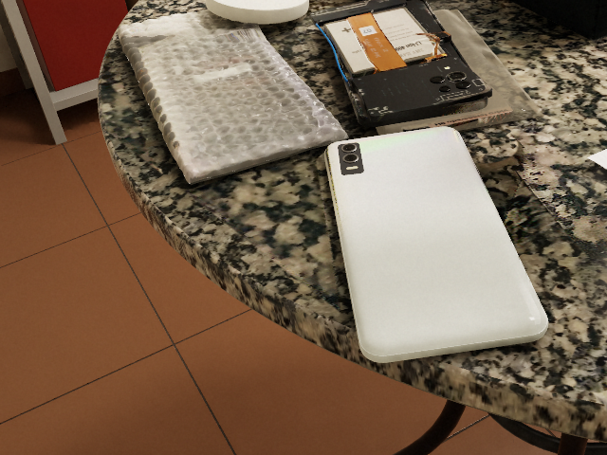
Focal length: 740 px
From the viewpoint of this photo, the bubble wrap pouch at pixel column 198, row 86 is 18.3 inches away.
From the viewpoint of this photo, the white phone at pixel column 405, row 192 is 14.1 inches away.
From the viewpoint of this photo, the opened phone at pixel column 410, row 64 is 17.9 inches away.
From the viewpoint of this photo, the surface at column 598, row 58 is 18.1 inches away.
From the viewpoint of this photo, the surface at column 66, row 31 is 74.7 inches away.
